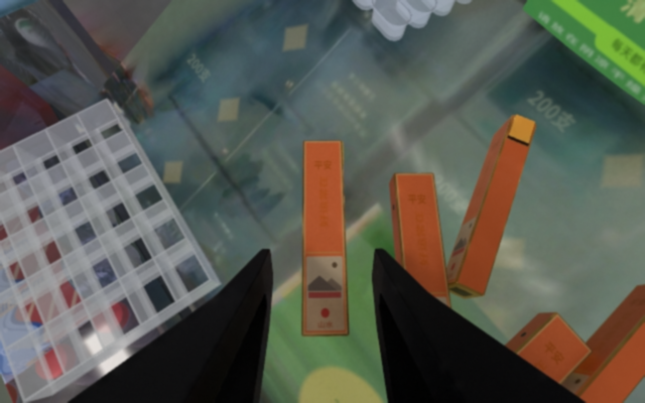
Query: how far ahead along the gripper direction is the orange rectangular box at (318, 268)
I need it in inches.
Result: 0.4 in
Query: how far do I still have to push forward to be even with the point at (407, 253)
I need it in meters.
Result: 0.014 m
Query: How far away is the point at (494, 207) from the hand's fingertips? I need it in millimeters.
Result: 73 mm
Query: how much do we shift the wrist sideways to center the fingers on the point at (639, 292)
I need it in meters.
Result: right 0.128 m
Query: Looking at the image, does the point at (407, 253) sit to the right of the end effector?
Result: yes
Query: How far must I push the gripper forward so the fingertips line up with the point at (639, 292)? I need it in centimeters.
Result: 0.7 cm
